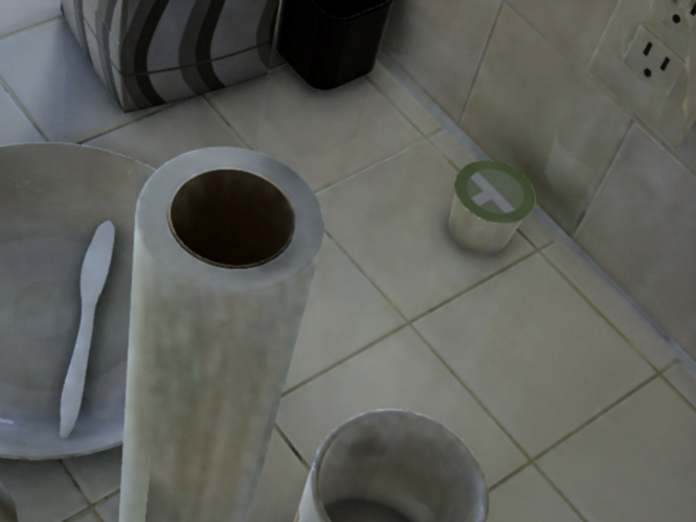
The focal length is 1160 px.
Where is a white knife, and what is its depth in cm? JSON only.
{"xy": [93, 287], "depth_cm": 66.8}
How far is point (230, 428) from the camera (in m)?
0.428
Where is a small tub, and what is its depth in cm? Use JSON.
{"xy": [497, 209], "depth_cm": 71.7}
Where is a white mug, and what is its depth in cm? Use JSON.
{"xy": [406, 468], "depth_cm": 58.8}
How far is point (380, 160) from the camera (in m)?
0.782
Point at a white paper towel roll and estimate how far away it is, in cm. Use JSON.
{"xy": [195, 477], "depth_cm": 45.7}
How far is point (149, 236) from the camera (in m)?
0.363
